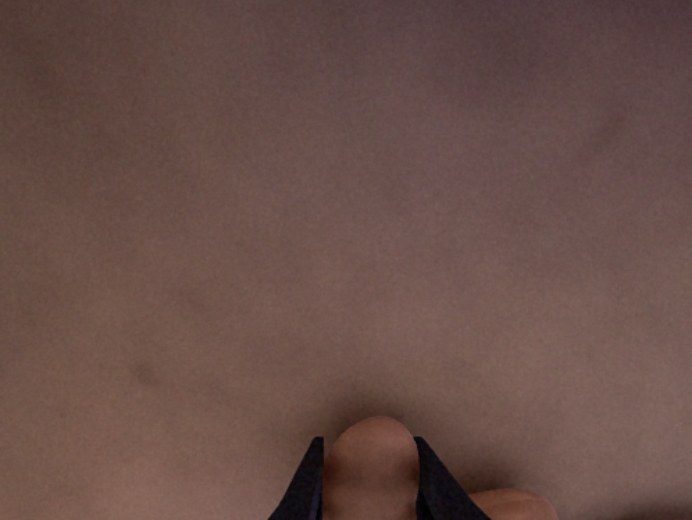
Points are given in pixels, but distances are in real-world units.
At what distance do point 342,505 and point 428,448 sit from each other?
0.03 meters

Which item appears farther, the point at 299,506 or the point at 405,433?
the point at 405,433

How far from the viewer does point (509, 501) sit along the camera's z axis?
4.63 inches

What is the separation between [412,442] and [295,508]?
0.04 meters

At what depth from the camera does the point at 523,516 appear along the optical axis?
11.4cm

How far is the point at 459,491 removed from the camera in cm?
8.8

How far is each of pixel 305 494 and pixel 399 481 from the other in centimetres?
3.1

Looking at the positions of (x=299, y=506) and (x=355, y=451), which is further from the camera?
(x=355, y=451)

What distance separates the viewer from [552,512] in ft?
0.38

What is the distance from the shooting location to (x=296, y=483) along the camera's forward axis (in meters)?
0.09

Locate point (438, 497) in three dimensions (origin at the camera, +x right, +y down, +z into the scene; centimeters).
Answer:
(2.3, 6.1, 8.7)

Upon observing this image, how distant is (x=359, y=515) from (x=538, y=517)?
0.06m

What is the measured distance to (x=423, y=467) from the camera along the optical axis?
0.10 metres

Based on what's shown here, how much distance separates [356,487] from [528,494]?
6.2cm

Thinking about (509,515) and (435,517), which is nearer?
(435,517)

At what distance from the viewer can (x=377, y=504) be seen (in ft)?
0.34

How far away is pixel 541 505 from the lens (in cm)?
11.6

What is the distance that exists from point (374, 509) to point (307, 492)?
1.19 inches

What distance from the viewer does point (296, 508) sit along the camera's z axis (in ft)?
0.27

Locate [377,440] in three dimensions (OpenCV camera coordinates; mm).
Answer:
(9, 55, 102)

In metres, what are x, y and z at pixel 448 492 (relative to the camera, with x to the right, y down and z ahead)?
(0.025, 0.060, 0.087)
